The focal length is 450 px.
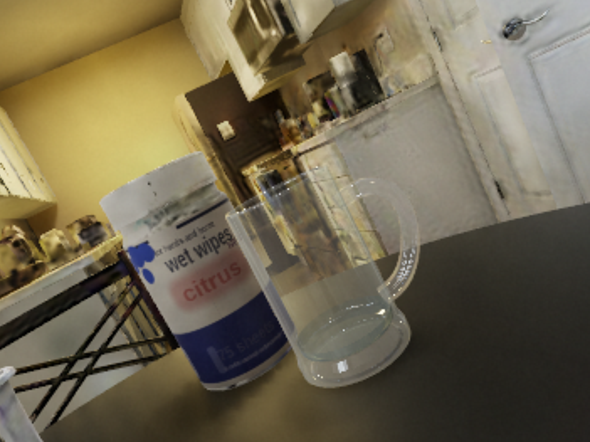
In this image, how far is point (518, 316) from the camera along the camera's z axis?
0.315 metres

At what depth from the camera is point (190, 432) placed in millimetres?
366

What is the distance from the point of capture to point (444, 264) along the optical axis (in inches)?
17.88

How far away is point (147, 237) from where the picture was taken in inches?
14.95

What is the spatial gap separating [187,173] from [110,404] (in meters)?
0.312

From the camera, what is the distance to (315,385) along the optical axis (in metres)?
0.348

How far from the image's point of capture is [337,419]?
29.6 cm

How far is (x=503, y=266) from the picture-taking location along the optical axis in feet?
1.294

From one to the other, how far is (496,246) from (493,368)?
0.190 meters

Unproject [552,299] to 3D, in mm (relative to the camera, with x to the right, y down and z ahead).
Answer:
(174, 55, 316)

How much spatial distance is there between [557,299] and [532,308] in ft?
0.054

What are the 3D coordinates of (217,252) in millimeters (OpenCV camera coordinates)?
(-70, 30, 392)

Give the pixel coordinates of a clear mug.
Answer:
(333, 325)

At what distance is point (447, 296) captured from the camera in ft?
1.273
